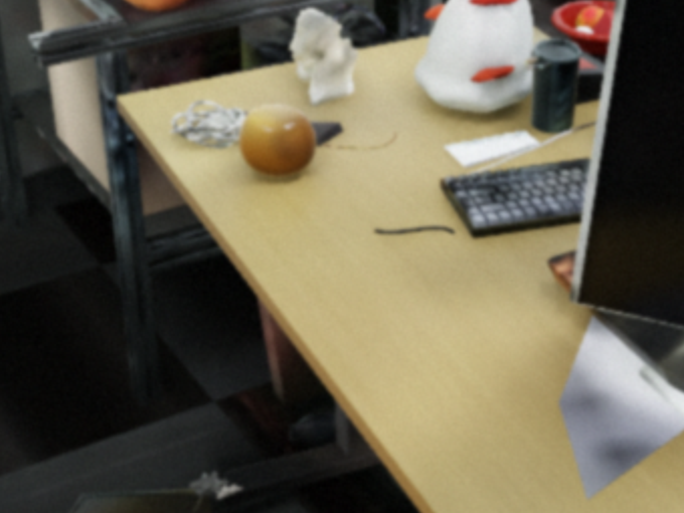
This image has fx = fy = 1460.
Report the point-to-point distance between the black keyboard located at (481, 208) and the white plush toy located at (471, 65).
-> 1 ft
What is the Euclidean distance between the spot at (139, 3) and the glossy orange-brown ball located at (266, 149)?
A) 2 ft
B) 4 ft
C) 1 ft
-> A
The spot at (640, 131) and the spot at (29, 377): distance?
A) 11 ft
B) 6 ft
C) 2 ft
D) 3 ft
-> B
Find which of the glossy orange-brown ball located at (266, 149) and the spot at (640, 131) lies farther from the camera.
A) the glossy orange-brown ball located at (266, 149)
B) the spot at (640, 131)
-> A
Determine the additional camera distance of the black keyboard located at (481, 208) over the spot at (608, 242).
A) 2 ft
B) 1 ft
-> B
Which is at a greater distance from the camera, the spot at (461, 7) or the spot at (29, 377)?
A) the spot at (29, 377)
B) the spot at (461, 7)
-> A
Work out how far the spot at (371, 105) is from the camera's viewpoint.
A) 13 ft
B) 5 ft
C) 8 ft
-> C
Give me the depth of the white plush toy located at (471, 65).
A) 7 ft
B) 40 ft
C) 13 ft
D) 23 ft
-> A
